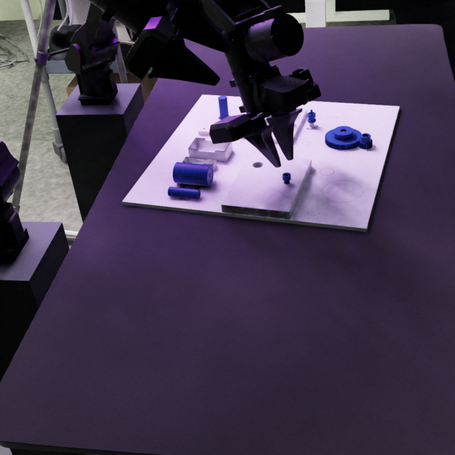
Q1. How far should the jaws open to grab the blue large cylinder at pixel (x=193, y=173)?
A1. Approximately 0.033 m.

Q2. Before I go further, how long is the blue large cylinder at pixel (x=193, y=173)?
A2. around 0.066 m

